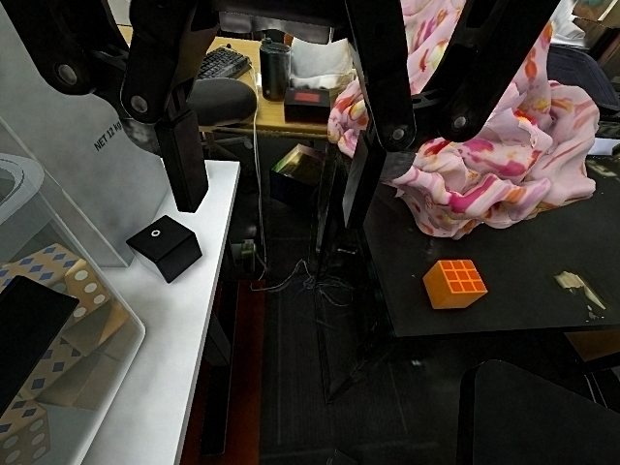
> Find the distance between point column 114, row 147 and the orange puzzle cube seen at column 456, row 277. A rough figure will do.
roughly 56 cm
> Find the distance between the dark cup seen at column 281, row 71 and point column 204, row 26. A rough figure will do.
roughly 71 cm
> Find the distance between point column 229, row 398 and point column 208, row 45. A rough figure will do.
roughly 106 cm
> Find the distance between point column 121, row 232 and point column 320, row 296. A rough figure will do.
roughly 87 cm
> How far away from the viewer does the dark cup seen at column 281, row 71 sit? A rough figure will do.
The depth is 68 cm.
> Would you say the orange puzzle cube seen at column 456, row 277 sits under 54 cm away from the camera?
yes
